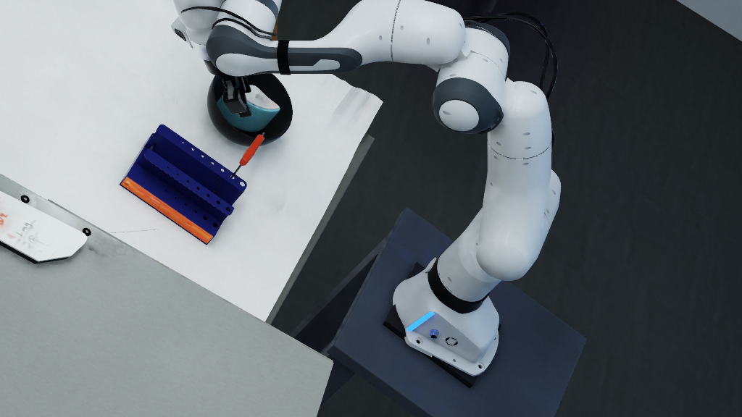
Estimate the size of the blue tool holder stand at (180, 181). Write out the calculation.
Real size ≈ 20.1 cm
Edge pixels: (138, 152), (229, 215)
Size in the image = √((229 − 138)² + (215 − 152)²) = 111 px
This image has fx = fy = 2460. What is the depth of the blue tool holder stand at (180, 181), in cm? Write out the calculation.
Distance = focal length × real size ÷ size in the image = 2460 × 20.1 ÷ 111 = 445.5 cm
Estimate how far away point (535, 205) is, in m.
4.25
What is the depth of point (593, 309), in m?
6.00
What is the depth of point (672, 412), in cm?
595.4
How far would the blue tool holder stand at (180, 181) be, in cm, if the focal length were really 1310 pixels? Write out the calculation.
Distance = focal length × real size ÷ size in the image = 1310 × 20.1 ÷ 111 = 237.2 cm
